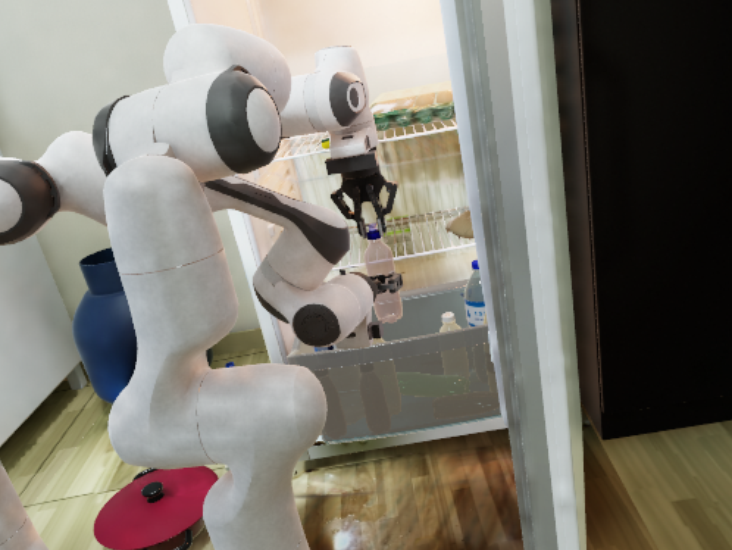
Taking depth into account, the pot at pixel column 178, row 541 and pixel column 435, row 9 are 1.36 meters apart.
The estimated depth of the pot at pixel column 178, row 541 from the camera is 1.30 meters.
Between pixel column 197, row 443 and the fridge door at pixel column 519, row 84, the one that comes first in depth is the fridge door at pixel column 519, row 84.
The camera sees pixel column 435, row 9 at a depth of 1.59 meters.
